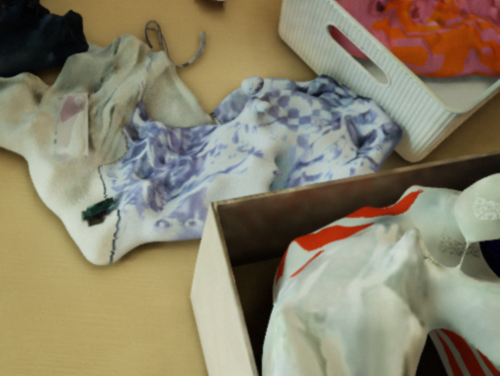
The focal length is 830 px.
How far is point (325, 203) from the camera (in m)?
0.805
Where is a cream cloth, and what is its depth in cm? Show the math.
Location: (106, 79)
Edge pixels: (32, 182), (170, 59)
Size in the image = sqrt((170 - 32)**2 + (182 - 59)**2) = 185 px
Actual size ~ 24.7 cm
Distance from the camera = focal length * actual size / size in the image = 830 * 24.7 / 185 = 110.8 cm
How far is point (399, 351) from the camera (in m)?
0.637
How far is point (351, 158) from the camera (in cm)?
100.8
